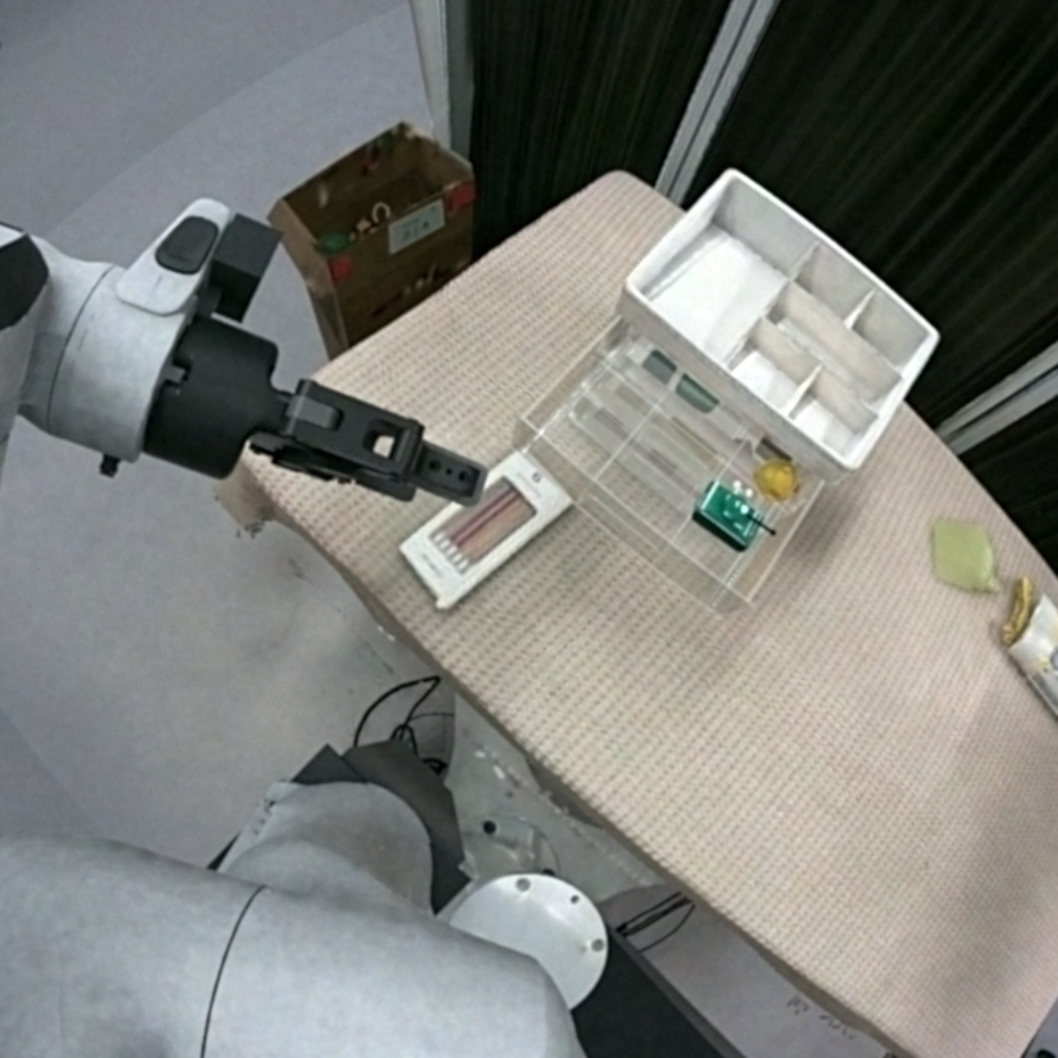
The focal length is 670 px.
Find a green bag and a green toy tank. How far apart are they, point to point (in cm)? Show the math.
Green bag: at (971, 571), depth ≈ 65.1 cm
Green toy tank: at (730, 526), depth ≈ 47.6 cm
Difference across the image ≈ 36.7 cm
Depth difference = 65.1 − 47.6 = 17.5 cm
Straight-line distance = √(difference across the image² + depth difference²) = √(36.7² + 17.5²) = 40.7 cm
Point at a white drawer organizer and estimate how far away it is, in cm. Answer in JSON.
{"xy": [697, 417], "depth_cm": 51.9}
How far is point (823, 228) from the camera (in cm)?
67.8
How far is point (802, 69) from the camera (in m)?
0.554
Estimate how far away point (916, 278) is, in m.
0.611
